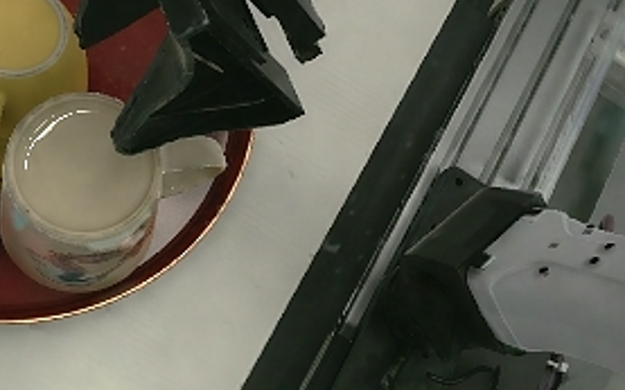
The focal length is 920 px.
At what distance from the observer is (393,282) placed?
24.03 inches

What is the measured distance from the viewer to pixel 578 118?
0.692 metres

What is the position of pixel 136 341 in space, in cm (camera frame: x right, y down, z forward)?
(-11.0, 9.1, 57.4)

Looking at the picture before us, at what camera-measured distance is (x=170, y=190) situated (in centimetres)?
57.3

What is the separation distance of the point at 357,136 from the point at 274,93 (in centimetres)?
30.2

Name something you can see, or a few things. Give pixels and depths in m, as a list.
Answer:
- cream patterned mug [68, 161]: 0.447 m

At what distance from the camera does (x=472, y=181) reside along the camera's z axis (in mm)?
650

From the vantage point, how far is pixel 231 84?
1.176ft

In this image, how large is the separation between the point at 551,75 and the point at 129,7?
40.2 cm

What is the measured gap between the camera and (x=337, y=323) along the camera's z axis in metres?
0.636

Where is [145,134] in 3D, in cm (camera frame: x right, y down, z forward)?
(-7.0, -2.6, 38.4)

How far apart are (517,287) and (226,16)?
0.227 metres

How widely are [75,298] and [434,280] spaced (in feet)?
0.730

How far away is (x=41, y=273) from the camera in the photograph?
0.532 meters

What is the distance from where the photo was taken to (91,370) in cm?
56.4
